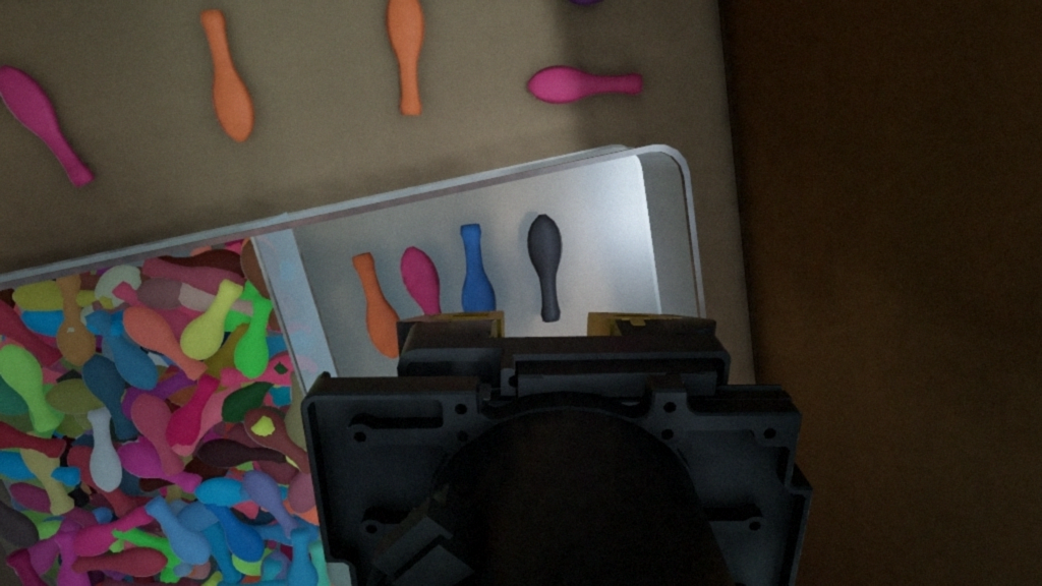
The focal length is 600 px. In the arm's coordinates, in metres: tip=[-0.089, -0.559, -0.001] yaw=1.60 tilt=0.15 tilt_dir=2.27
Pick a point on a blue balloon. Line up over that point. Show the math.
Blue balloon: at (470, 234)
Spot straight below the gripper: (526, 295)
Gap right in the picture ≈ -0.024 m
Gap up in the picture ≈ 0.029 m
Picture right, in the arm's axes = (cos(yaw), sin(yaw)) = (cos(1.60), sin(1.60)) = (-0.029, 1.000)
Picture up, in the arm's axes = (-sin(yaw), cos(yaw)) = (-1.000, -0.029)
Move = gap right * picture right + gap up * picture up = -0.024 * (-0.029, 1.000) + 0.029 * (-1.000, -0.029) = (-0.028, -0.025) m
Goal = tip + move = (-0.089, -0.559) + (-0.028, -0.025) = (-0.117, -0.584) m
Length of the move = sqrt((-0.028)^2 + (-0.025)^2) = 0.038 m
Lined up to begin with (within 0.02 m)? 0.038 >= 0.02, so no
